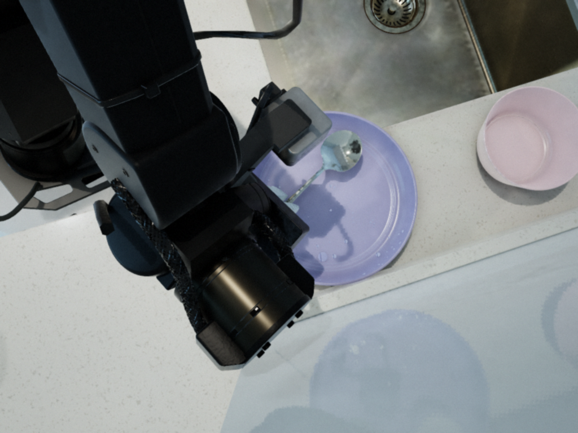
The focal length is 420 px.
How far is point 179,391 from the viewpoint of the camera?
0.484m

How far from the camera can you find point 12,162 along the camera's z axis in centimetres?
48.4

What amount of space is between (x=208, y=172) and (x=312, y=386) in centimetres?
13.2

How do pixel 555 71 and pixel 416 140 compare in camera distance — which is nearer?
pixel 416 140

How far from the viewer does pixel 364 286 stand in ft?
1.494

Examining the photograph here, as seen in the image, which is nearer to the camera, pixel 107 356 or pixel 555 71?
pixel 107 356

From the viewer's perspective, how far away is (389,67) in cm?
74.0

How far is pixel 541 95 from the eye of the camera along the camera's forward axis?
0.481 meters

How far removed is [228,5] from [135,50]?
1.415ft

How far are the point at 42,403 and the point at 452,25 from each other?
0.837 meters

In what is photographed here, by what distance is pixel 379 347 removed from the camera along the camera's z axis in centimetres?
26.8

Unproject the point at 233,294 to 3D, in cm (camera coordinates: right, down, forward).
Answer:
(-3.1, 4.3, 23.6)

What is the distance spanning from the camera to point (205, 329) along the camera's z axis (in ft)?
0.782

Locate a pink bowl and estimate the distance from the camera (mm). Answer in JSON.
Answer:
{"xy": [525, 118], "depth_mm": 515}

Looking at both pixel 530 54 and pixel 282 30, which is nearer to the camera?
pixel 282 30

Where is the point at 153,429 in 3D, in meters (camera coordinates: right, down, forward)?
(-0.153, 0.242, 0.480)

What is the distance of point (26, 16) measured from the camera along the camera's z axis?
27.9 centimetres

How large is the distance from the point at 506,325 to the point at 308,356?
132 mm
